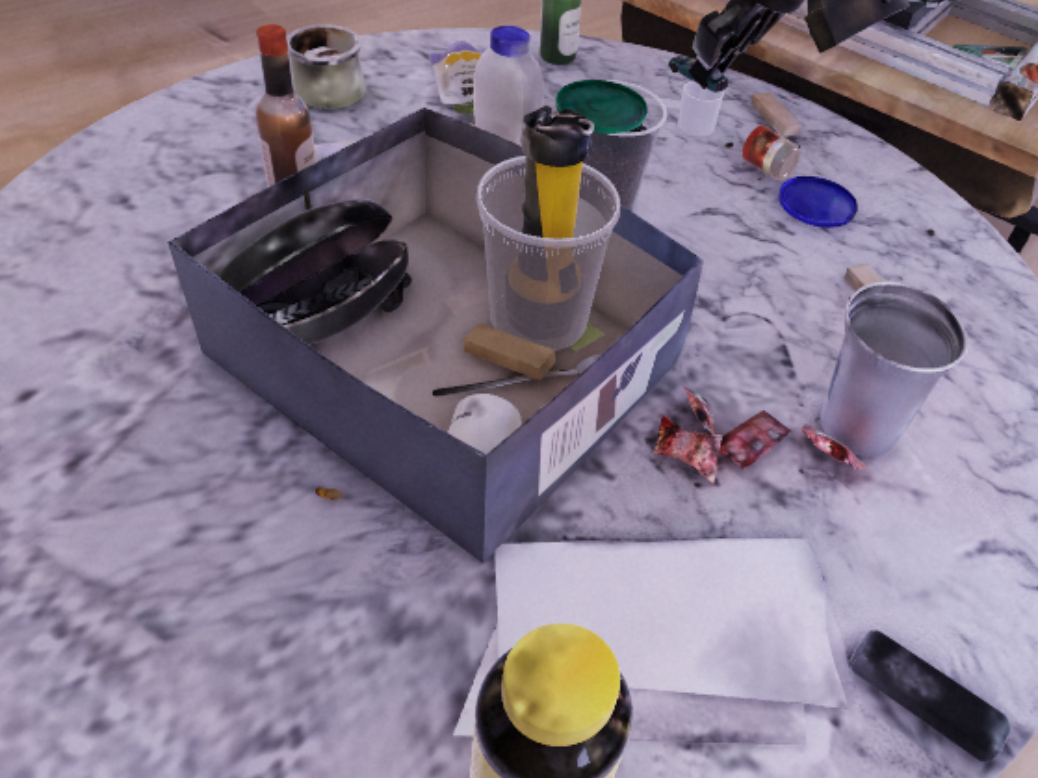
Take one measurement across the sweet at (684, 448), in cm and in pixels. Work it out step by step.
Real size ≈ 5.1 cm
Endpoints: (657, 439), (718, 459)
Apparent size = √((718 - 657)² + (459 - 439)²) = 64 px
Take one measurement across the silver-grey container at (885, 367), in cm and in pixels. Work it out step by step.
Real size ≈ 7.9 cm
Endpoints: (845, 336), (925, 398)
Apparent size = √((925 - 845)² + (398 - 336)²) = 101 px
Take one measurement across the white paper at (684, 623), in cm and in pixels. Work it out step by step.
Real size ≈ 22.9 cm
Endpoints: (498, 623), (825, 623)
Apparent size = 825 - 498 = 327 px
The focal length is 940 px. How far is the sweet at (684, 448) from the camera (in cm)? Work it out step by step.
Distance = focal length · real size / apparent size = 940 · 5.1 / 64 = 74.9 cm
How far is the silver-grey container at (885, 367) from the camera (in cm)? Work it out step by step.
Distance = focal length · real size / apparent size = 940 · 7.9 / 101 = 73.5 cm
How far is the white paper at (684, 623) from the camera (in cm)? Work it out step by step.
Distance = focal length · real size / apparent size = 940 · 22.9 / 327 = 65.8 cm
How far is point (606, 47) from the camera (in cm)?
123.9
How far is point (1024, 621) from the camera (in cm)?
69.0
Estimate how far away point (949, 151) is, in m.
1.159
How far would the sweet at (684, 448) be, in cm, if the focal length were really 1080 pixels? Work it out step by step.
Distance = focal length · real size / apparent size = 1080 · 5.1 / 64 = 86.1 cm
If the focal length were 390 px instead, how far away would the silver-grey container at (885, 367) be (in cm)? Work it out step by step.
Distance = focal length · real size / apparent size = 390 · 7.9 / 101 = 30.5 cm
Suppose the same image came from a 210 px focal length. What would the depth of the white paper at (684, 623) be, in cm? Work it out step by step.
Distance = focal length · real size / apparent size = 210 · 22.9 / 327 = 14.7 cm
